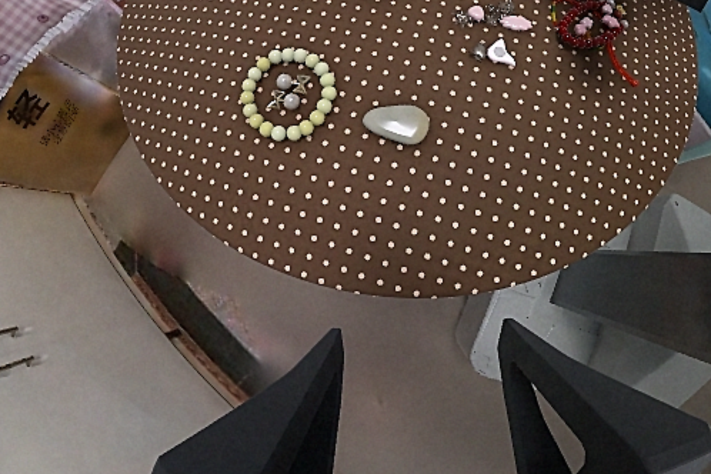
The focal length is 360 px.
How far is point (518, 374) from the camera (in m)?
0.10
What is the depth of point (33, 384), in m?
0.37
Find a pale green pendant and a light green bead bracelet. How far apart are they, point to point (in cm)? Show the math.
Pale green pendant: at (409, 119), depth ≈ 22.6 cm
Light green bead bracelet: at (254, 120), depth ≈ 22.5 cm
Gap in the image plane ≈ 10.4 cm
Depth gap = 22.6 − 22.5 = 0.1 cm
Total distance = √(gap in the image plane² + depth gap²) = √(10.4² + 0.1²) = 10.4 cm
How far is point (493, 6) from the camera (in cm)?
23.7
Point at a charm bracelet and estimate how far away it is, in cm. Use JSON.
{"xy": [516, 23], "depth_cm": 23.4}
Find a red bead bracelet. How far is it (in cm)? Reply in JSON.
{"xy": [573, 40], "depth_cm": 22.7}
